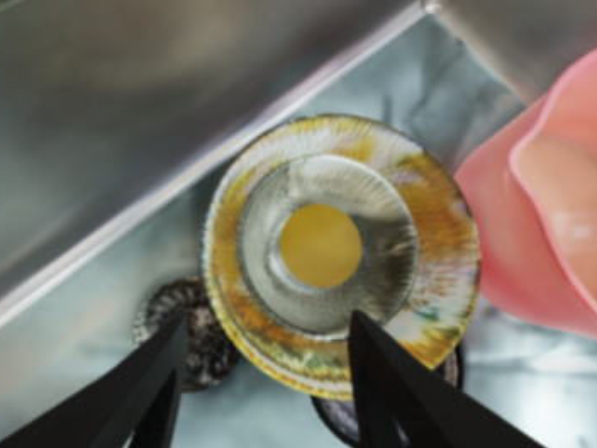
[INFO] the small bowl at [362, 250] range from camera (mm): 278
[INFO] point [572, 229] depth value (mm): 309
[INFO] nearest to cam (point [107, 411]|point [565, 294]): point [107, 411]
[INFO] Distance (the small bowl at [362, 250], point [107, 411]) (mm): 229
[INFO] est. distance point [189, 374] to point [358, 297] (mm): 122
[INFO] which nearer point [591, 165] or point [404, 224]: point [404, 224]
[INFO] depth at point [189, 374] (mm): 240
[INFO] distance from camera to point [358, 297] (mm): 262
